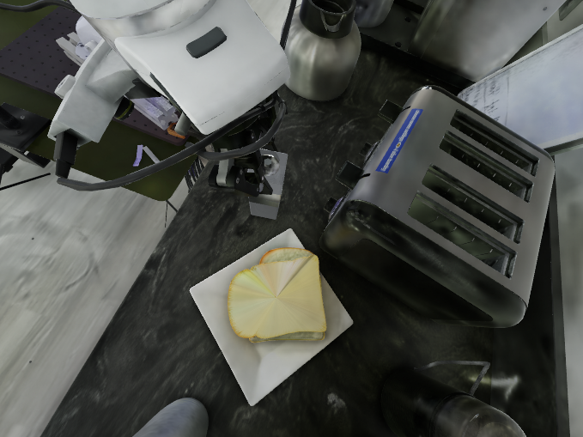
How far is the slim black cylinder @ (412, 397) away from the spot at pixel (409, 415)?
19 mm

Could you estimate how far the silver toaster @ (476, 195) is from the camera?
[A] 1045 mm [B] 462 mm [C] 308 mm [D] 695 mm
[C]

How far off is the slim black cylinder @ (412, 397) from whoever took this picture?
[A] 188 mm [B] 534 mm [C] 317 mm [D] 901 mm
[C]

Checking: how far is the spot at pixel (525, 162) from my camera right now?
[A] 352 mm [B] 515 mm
[A]

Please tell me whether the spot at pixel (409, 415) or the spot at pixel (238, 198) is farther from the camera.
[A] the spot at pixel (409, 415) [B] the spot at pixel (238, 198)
[B]

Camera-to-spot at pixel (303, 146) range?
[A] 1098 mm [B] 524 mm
[B]

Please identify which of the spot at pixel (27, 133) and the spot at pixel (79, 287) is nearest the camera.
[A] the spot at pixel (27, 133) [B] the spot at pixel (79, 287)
[A]

